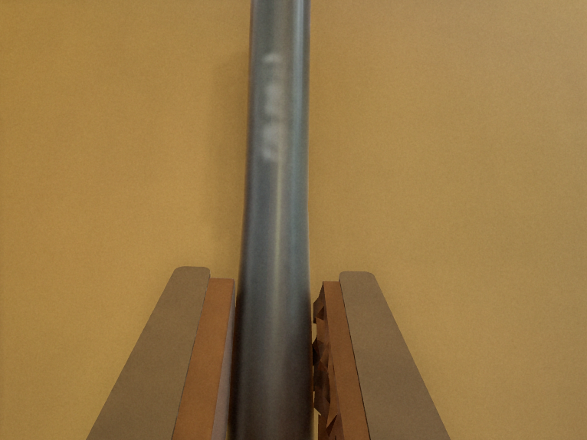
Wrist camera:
Which lies at a shorter distance from the camera: the pen at (281,298) or the point at (470,392)?
A) the pen at (281,298) B) the point at (470,392)
-> A) the pen at (281,298)
does the point at (519,392) sit closer to the lens than the point at (557,113) does
A) No B) Yes
-> B) Yes
How far apart are the pen at (281,298) and the point at (519,392) in real space, point to point?
A) 0.077 metres B) 0.151 metres C) 0.039 metres
-> A) 0.077 metres
Depth of the point at (165,149) from the viewer?
A) 0.090 metres B) 0.135 metres
-> B) 0.135 metres
Not the pixel distance, the real one: how far is the point at (98,123) from the point at (30,14)?
A) 0.042 metres B) 0.020 metres C) 0.009 metres
-> A) 0.042 metres
Estimate depth: the point at (30,14).
A) 0.150 metres B) 0.295 metres
-> A) 0.150 metres
How far does the point at (241,56) lie from the point of view of this shot?
A) 0.095 metres B) 0.062 metres C) 0.148 metres
-> C) 0.148 metres
Estimate the distance from the camera to the point at (98,123).
A) 0.137 metres B) 0.091 metres
-> A) 0.137 metres
